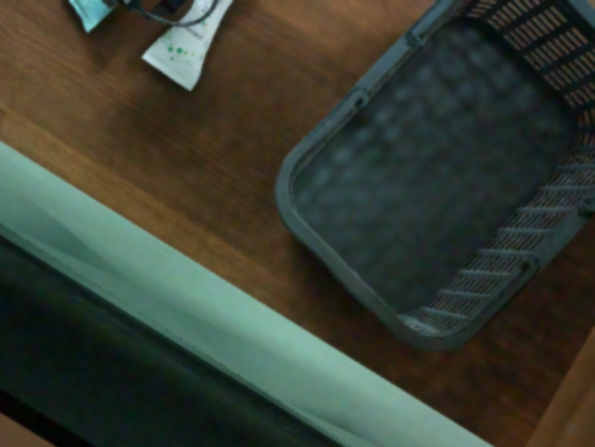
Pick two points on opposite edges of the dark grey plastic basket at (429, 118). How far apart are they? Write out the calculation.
Physical size ~ 30.5 cm
Edges: (379, 58), (566, 243)
Size in pixels = sqrt((566 - 379)**2 + (243 - 58)**2) = 263 px
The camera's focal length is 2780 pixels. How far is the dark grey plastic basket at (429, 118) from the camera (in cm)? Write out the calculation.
Distance from the camera = focal length * physical size / size in pixels = 2780 * 30.5 / 263 = 322.4 cm
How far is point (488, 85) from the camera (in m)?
3.462
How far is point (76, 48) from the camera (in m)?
3.441
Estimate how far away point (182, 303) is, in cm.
210.5
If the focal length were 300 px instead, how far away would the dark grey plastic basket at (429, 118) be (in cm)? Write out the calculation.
Distance from the camera = focal length * physical size / size in pixels = 300 * 30.5 / 263 = 34.8 cm
